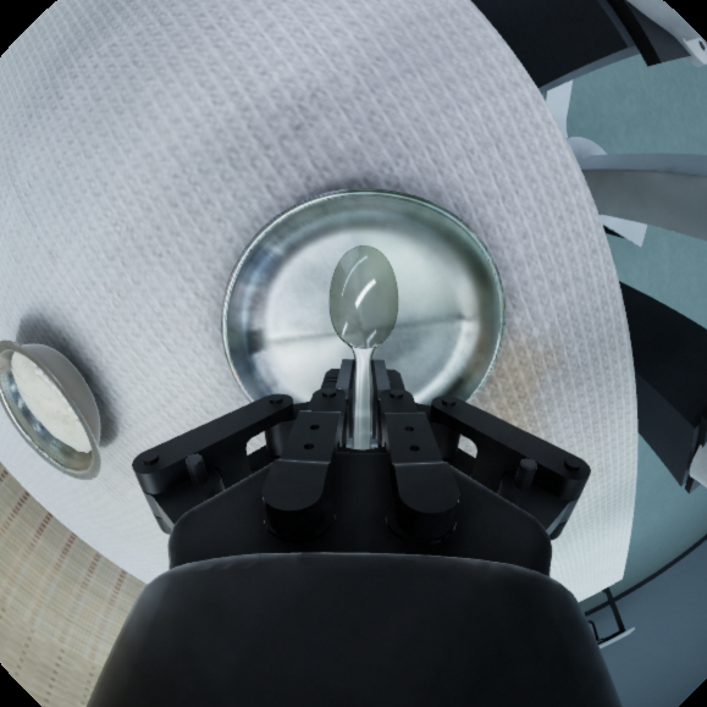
Could you estimate how far the silver bowl at (89, 415) is from the camera? Round it.
Answer:
It's 18cm away.
Order the spot at (309, 53) and the spot at (600, 250) by distance to the camera: which is closest?
Answer:
The spot at (309, 53) is the nearer one.
What's the distance from my viewpoint to the spot at (165, 502)? Round it.
Answer:
The depth is 7cm.
Does the spot at (141, 288) fall at a range of less than 40cm from the camera? Yes or no?
Answer:
yes
how far away is the spot at (181, 377) from the camera in this shot
Round it.
Answer:
The depth is 19cm.
What's the distance to the spot at (515, 105) from the camera position? Round it.
Answer:
I'd estimate 11cm.
